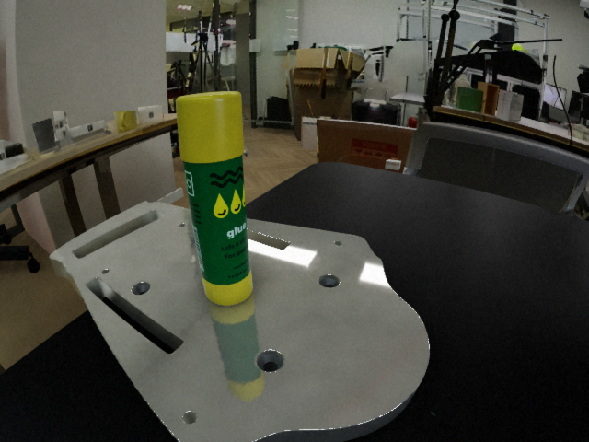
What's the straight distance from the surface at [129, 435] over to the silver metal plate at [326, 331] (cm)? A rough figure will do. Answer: 12
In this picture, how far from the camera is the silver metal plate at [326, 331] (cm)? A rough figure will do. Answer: 15
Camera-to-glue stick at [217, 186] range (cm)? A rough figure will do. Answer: 13
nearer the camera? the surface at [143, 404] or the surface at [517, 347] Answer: surface at [143, 404]
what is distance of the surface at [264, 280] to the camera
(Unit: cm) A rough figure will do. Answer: 19
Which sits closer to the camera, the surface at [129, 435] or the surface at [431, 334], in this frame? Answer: surface at [129, 435]
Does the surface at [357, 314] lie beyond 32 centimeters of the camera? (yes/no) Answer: no
